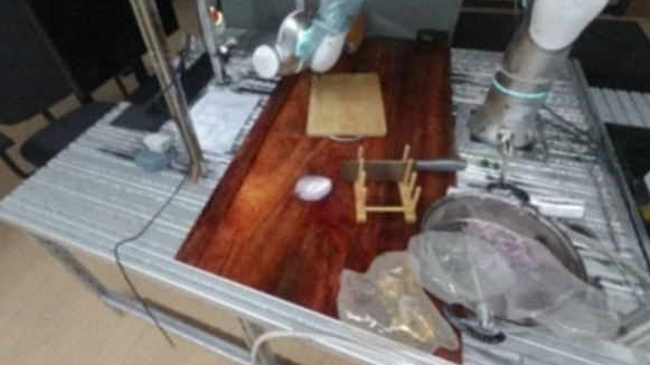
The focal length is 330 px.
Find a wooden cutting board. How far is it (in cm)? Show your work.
Pixel: (336, 108)
Opposite edges: (308, 108), (382, 106)
Size in the image = √((382 - 308)² + (108 - 106)²) = 74 px
Real size ≈ 23.5 cm
Depth = focal length · real size / size in the image = 330 · 23.5 / 74 = 104.8 cm
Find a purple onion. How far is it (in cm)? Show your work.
Pixel: (305, 188)
Opposite edges: (297, 182), (327, 194)
Size in the image = √((327 - 297)² + (194 - 182)²) = 32 px
Real size ≈ 8.3 cm
Depth = focal length · real size / size in the image = 330 · 8.3 / 32 = 85.6 cm
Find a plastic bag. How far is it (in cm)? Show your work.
Pixel: (404, 317)
Opposite edges: (354, 336), (426, 294)
Size in the image = √((426 - 354)² + (336 - 294)²) = 83 px
Real size ≈ 15.1 cm
Depth = focal length · real size / size in the image = 330 · 15.1 / 83 = 60.0 cm
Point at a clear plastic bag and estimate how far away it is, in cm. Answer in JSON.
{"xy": [574, 314], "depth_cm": 50.1}
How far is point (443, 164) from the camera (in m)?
0.768
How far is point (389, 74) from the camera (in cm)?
123.2
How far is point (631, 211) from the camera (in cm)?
74.4
